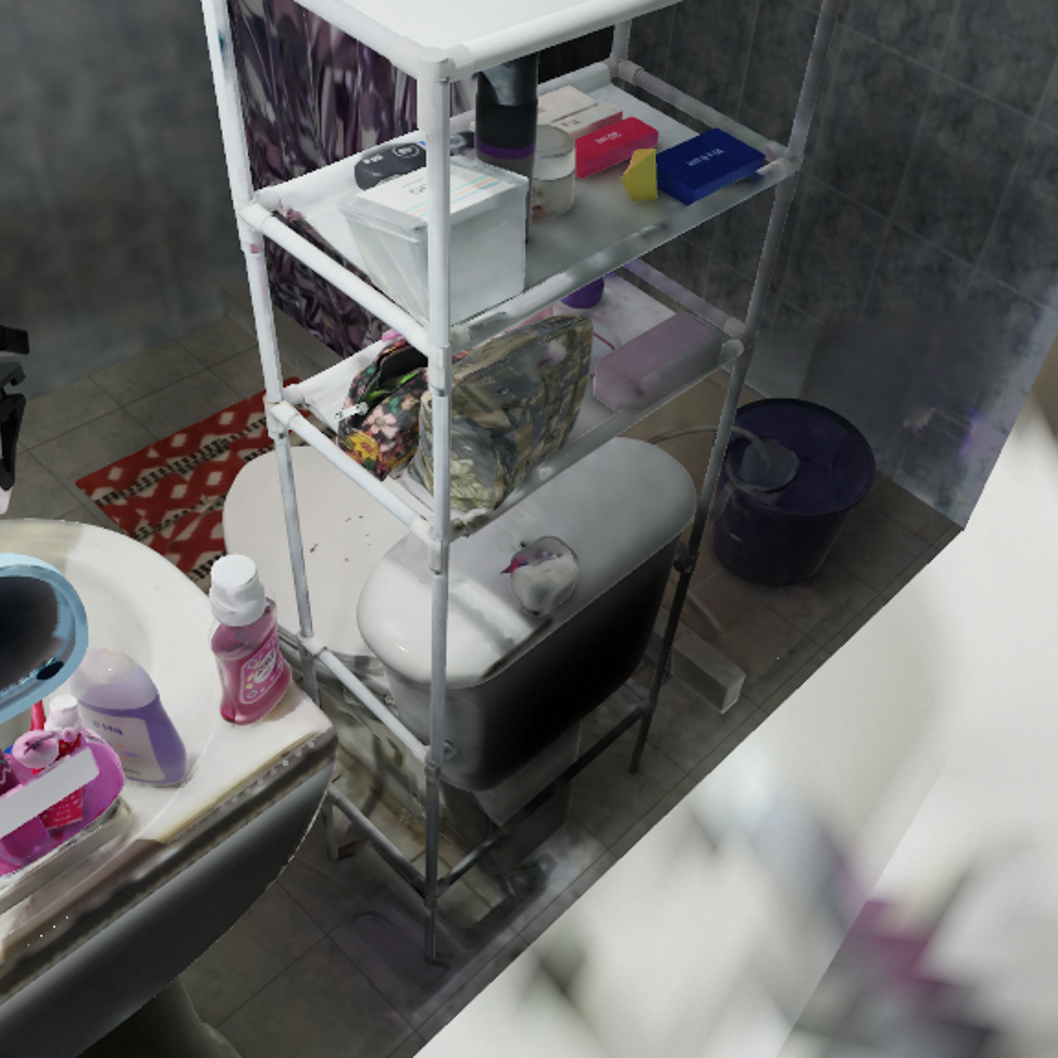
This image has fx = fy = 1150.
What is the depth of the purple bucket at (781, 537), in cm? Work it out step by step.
True size ≈ 38.1 cm
Edges: (767, 585), (816, 404)
Apparent size = √((816 - 767)² + (585 - 404)²) = 188 px
Distance from the camera = focal length × true size / apparent size = 1150 × 38.1 / 188 = 233.1 cm
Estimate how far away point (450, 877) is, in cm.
158.8
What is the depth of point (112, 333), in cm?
245.7
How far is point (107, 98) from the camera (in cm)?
215.6
